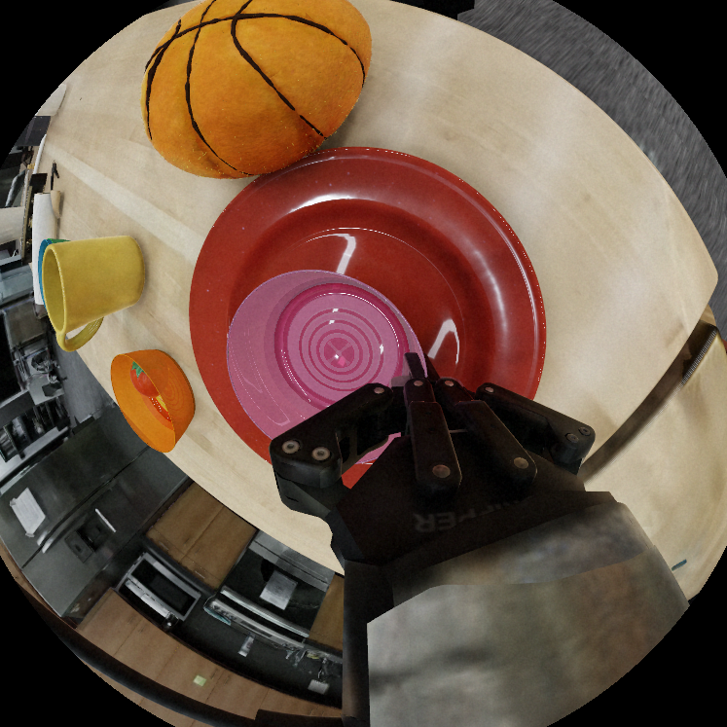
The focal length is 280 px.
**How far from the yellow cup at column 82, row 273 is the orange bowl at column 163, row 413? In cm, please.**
20.0 centimetres

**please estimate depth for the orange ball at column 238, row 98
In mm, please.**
It's 71 millimetres away.

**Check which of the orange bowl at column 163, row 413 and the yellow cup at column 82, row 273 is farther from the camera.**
That would be the orange bowl.

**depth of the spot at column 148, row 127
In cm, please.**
That's 7.9 centimetres.

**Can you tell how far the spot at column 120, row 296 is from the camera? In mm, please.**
It's roughly 199 millimetres from the lens.

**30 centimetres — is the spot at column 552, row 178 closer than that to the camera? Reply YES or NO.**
YES

